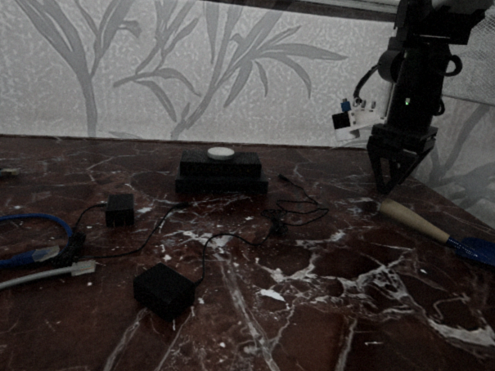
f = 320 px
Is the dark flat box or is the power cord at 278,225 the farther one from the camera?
The dark flat box.
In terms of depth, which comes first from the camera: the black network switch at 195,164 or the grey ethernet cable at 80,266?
The grey ethernet cable.
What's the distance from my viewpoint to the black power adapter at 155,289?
~11.5 inches.
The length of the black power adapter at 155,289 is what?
~2.7 inches.
